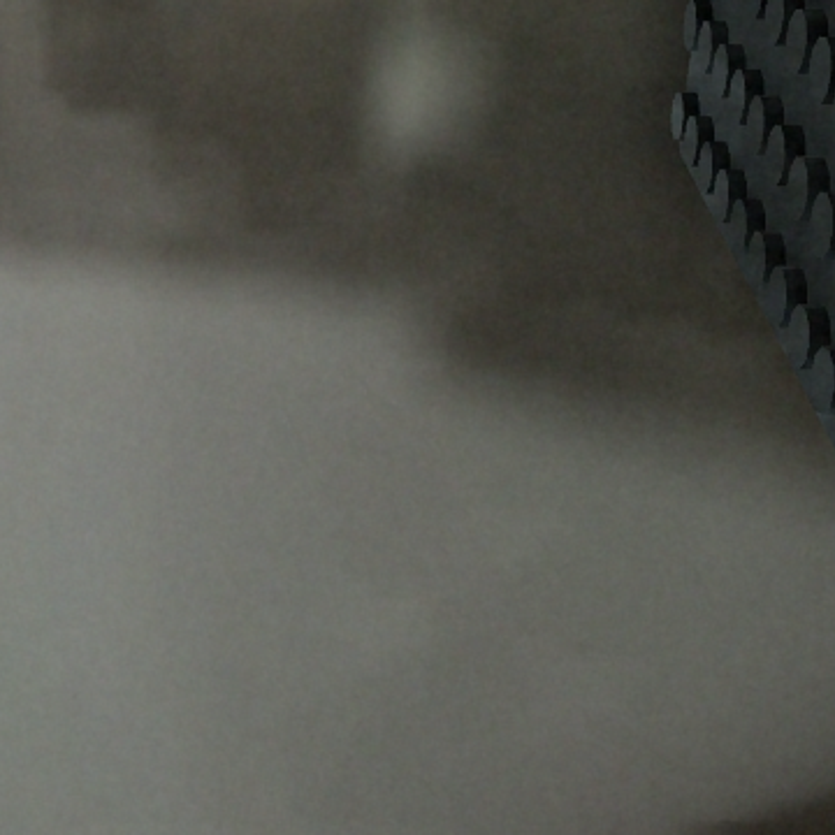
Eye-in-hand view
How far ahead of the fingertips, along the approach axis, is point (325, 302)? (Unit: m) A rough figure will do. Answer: Around 0.01 m
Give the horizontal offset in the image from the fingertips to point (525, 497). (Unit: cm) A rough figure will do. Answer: 2 cm right
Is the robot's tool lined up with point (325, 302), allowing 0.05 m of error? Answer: Yep
